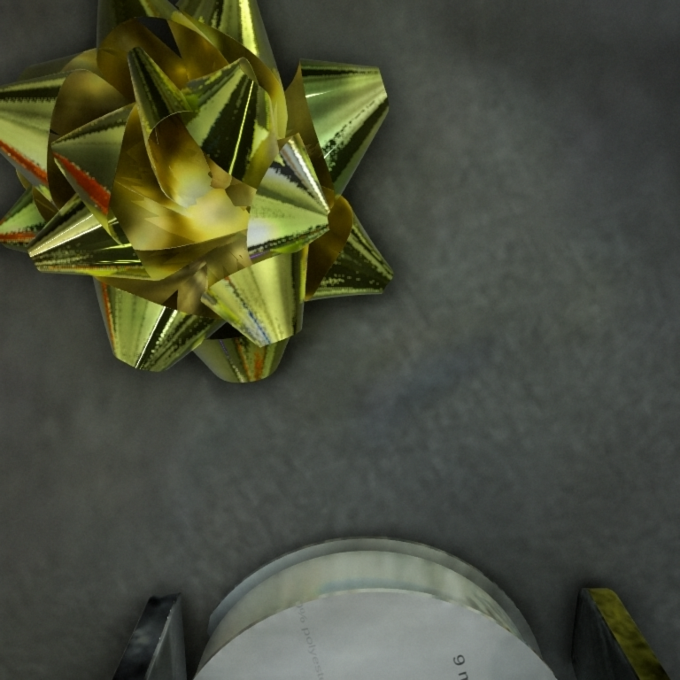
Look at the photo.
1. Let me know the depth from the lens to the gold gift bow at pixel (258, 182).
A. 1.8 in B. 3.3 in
B
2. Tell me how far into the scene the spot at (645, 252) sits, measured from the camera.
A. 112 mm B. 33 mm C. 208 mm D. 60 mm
A
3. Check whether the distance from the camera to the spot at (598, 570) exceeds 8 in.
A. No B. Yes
A
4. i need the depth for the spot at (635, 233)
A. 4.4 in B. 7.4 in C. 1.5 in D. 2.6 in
A
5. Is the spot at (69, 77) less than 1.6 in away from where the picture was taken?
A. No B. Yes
A
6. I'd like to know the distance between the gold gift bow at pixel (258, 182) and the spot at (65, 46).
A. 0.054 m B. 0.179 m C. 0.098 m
A
